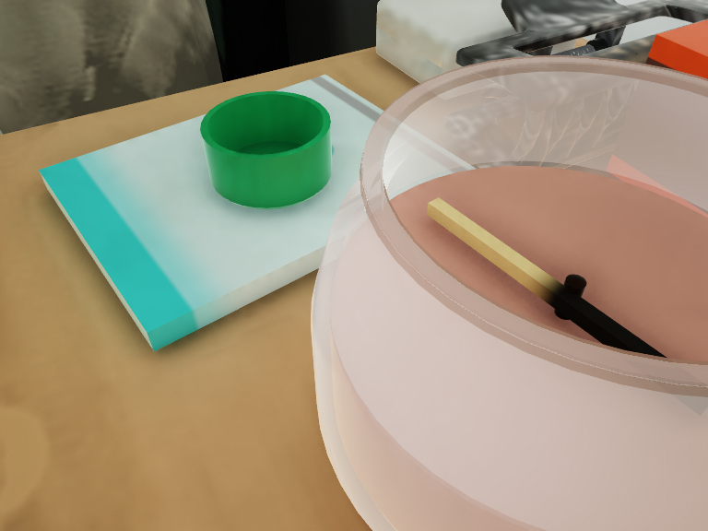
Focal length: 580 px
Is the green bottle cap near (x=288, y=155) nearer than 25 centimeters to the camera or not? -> Yes.
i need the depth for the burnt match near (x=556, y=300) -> 7.4 centimeters.
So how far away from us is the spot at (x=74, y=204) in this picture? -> 13.8 centimeters.
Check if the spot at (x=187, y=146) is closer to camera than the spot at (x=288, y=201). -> No.
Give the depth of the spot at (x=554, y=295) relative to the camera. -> 7.4 centimeters.
